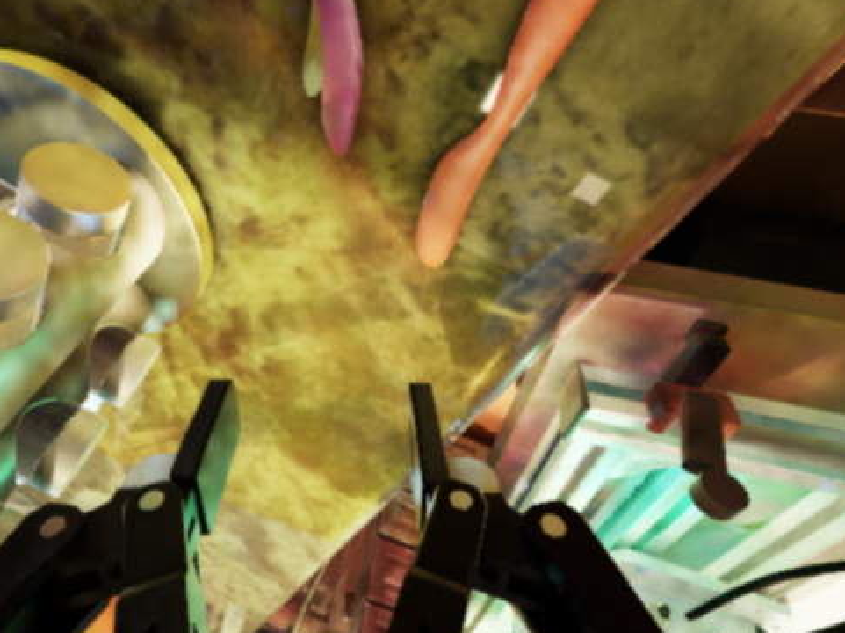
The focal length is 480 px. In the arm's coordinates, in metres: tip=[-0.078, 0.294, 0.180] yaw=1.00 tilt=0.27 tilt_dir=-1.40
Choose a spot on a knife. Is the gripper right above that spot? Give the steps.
Knife: at (345, 50)
Going straight down, the gripper lands at: (390, 189)
Offset right in the picture ~ -0.022 m
Offset up in the picture ~ 0.070 m
Picture right, in the arm's axes = (cos(yaw), sin(yaw)) = (cos(1.00), sin(1.00)) = (0.540, 0.841)
Picture up, in the arm's axes = (-sin(yaw), cos(yaw)) = (-0.841, 0.540)
Move = offset right * picture right + offset up * picture up = -0.022 * (0.540, 0.841) + 0.070 * (-0.841, 0.540) = (-0.071, 0.019) m
Goal = tip + move = (-0.078, 0.294) + (-0.071, 0.019) = (-0.149, 0.313) m
Distance to move = sqrt((-0.071)**2 + 0.019**2) = 0.073 m
Lined up (within 0.02 m)? 0.073 >= 0.02, so no
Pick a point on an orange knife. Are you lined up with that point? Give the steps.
Orange knife: at (441, 222)
Going straight down, the gripper lands at: (390, 189)
Offset right in the picture ~ 0.029 m
Offset up in the picture ~ -0.014 m
Picture right, in the arm's axes = (cos(yaw), sin(yaw)) = (cos(1.00), sin(1.00)) = (0.540, 0.841)
Picture up, in the arm's axes = (-sin(yaw), cos(yaw)) = (-0.841, 0.540)
Move = offset right * picture right + offset up * picture up = 0.029 * (0.540, 0.841) + (-0.014) * (-0.841, 0.540) = (0.027, 0.017) m
Goal = tip + move = (-0.078, 0.294) + (0.027, 0.017) = (-0.051, 0.311) m
Distance to move = sqrt(0.027**2 + 0.017**2) = 0.032 m
Lined up (within 0.02 m)? 0.032 >= 0.02, so no
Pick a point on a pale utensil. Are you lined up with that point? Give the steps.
Pale utensil: at (313, 78)
Going straight down, the gripper lands at: (390, 189)
Offset right in the picture ~ -0.038 m
Offset up in the picture ~ 0.056 m
Picture right, in the arm's axes = (cos(yaw), sin(yaw)) = (cos(1.00), sin(1.00)) = (0.540, 0.841)
Picture up, in the arm's axes = (-sin(yaw), cos(yaw)) = (-0.841, 0.540)
Move = offset right * picture right + offset up * picture up = -0.038 * (0.540, 0.841) + 0.056 * (-0.841, 0.540) = (-0.068, -0.002) m
Goal = tip + move = (-0.078, 0.294) + (-0.068, -0.002) = (-0.146, 0.292) m
Distance to move = sqrt((-0.068)**2 + (-0.002)**2) = 0.068 m
Lined up (within 0.02 m)? 0.068 >= 0.02, so no
